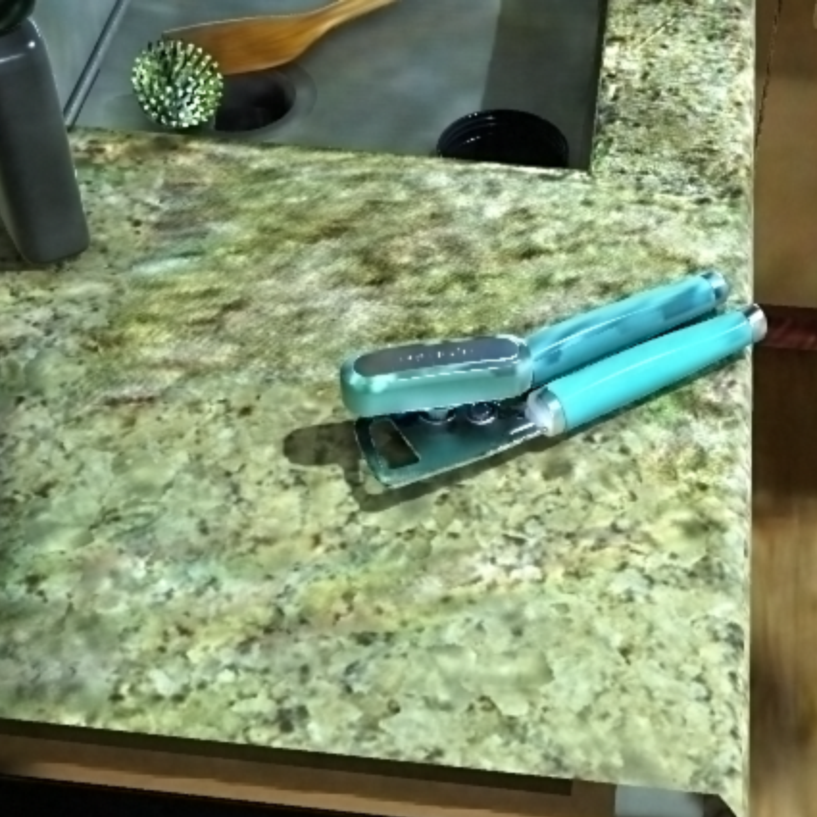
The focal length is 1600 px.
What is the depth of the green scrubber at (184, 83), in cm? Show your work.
Actual size ≈ 6.4 cm
Edges: (133, 83), (222, 83)
Apparent size = 222 − 133 = 89 px
Depth = focal length × actual size / apparent size = 1600 × 6.4 / 89 = 115.1 cm
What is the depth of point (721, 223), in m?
0.860
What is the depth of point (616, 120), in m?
0.921
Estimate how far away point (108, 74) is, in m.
1.213
